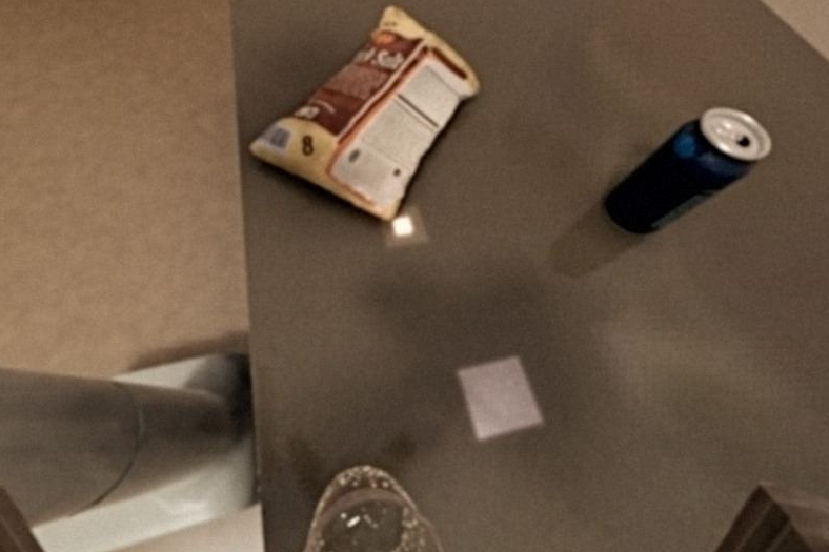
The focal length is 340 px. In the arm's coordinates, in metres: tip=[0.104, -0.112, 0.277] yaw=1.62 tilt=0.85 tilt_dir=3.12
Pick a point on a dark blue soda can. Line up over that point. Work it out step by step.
Dark blue soda can: at (693, 155)
Spot straight below the gripper: (357, 434)
Offset right in the image ≈ 0.276 m
Offset up in the image ≈ 0.212 m
Image right, in the arm's axes = (cos(yaw), sin(yaw)) = (cos(1.62), sin(1.62)) = (-0.049, 0.999)
Image up, in the arm's axes = (-sin(yaw), cos(yaw)) = (-0.999, -0.049)
Move = offset right × image right + offset up × image up = 0.276 × (-0.049, 0.999) + 0.212 × (-0.999, -0.049) = (-0.225, 0.265) m
Target = tip + move = (0.104, -0.112) + (-0.225, 0.265) = (-0.121, 0.153) m
Length of the move = √((-0.225)² + 0.265²) = 0.348 m
Lined up before moving (within 0.02 m)? 0.348 ≥ 0.02, so no
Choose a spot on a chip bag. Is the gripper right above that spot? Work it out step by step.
Chip bag: at (399, 109)
Spot straight below the gripper: (357, 434)
Offset right in the image ≈ 0.038 m
Offset up in the image ≈ 0.320 m
Image right, in the arm's axes = (cos(yaw), sin(yaw)) = (cos(1.62), sin(1.62)) = (-0.049, 0.999)
Image up, in the arm's axes = (-sin(yaw), cos(yaw)) = (-0.999, -0.049)
Move = offset right × image right + offset up × image up = 0.038 × (-0.049, 0.999) + 0.320 × (-0.999, -0.049) = (-0.322, 0.022) m
Target = tip + move = (0.104, -0.112) + (-0.322, 0.022) = (-0.218, -0.090) m
Length of the move = √((-0.322)² + 0.022²) = 0.323 m
Lined up (within 0.02 m)? 0.323 ≥ 0.02, so no
